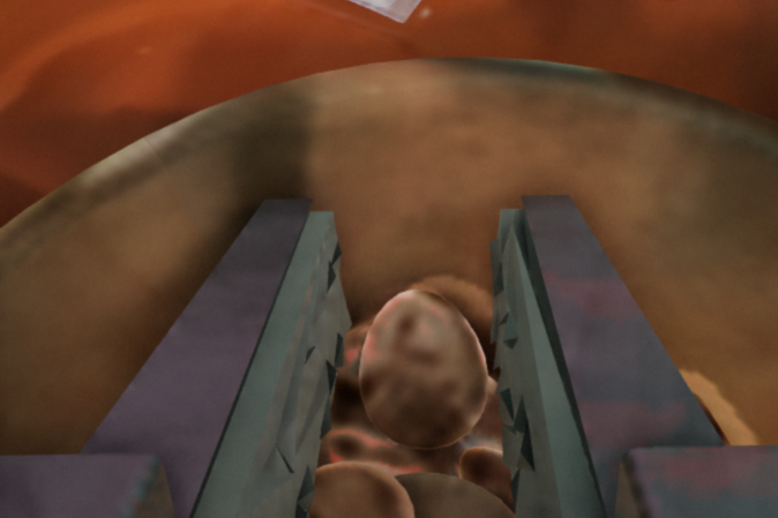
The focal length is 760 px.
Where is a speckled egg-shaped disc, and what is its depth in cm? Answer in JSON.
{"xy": [398, 362], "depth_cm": 8.1}
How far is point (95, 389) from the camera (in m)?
0.07
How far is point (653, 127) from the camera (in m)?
0.07
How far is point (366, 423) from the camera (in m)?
0.08
